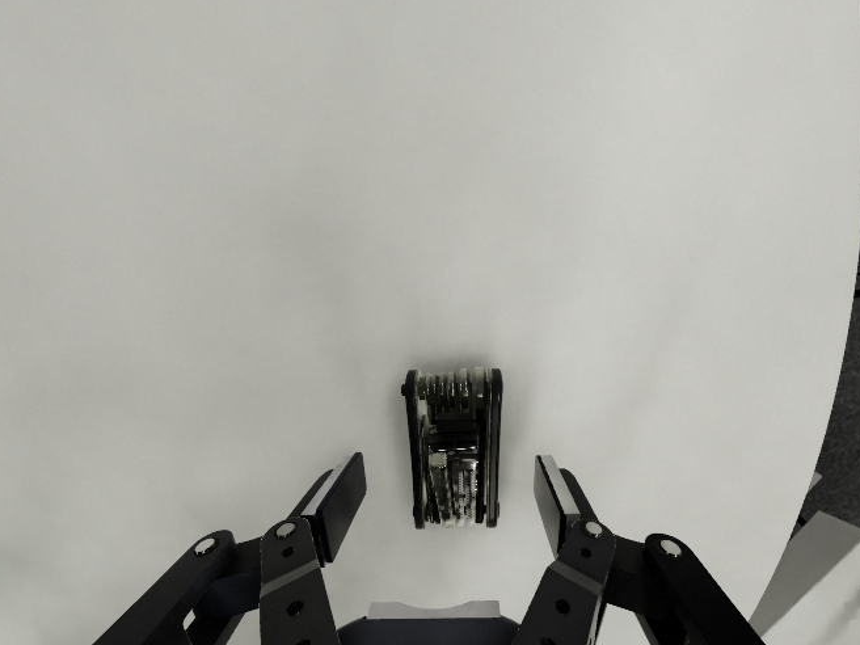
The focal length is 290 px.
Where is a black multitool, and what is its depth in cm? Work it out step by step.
Pixel: (463, 451)
Edges: (410, 449), (499, 447)
Span in pixels = √((499 − 410)² + (449 − 447)²) = 89 px
Actual span ≈ 4.0 cm
Depth = focal length × actual span / span in pixels = 290 × 4.0 / 89 = 13.0 cm
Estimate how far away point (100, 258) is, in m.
0.135
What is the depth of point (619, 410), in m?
0.156
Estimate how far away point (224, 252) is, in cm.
13.4
